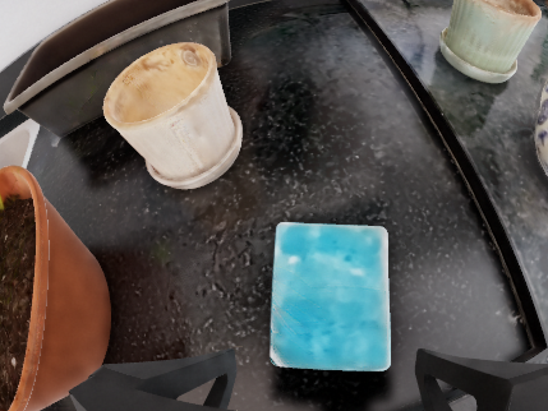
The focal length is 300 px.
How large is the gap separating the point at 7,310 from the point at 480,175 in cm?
40.8

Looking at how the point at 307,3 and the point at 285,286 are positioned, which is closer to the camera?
the point at 285,286

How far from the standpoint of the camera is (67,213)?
0.967 feet

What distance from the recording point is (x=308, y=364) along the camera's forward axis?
0.562ft

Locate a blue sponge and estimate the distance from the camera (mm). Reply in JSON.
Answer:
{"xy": [312, 313], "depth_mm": 185}

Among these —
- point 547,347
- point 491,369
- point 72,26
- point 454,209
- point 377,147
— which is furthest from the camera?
point 72,26

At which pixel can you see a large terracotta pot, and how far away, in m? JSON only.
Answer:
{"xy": [32, 276], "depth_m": 0.173}

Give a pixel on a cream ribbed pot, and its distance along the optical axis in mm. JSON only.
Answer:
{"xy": [153, 119], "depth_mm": 185}

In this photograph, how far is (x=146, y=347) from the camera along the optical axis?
21.7cm

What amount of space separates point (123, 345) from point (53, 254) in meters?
0.108

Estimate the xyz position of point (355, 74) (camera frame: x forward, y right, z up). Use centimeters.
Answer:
(30.5, 8.9, 14.9)

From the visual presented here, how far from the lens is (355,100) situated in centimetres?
28.8

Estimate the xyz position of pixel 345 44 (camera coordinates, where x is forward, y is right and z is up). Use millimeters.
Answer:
(334, 85, 208)

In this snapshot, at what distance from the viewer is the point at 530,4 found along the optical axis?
0.585ft

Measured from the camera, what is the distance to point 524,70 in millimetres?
252

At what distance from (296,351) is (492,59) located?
0.329 meters

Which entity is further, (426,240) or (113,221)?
(113,221)

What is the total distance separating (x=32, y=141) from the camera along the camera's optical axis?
0.378m

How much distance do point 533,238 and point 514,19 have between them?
0.204 meters

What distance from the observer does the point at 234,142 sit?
26.6cm
